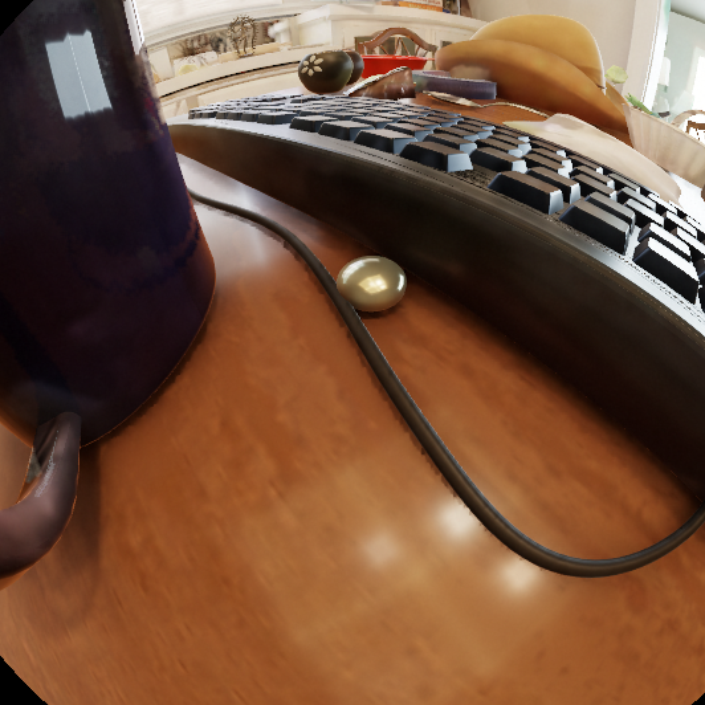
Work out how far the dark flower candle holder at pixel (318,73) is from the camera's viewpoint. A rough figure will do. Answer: 27cm.
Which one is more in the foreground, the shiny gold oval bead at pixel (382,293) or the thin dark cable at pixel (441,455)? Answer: The thin dark cable.
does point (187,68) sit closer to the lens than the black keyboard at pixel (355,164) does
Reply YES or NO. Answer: NO.
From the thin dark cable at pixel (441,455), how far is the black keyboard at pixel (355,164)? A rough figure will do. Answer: 7cm.
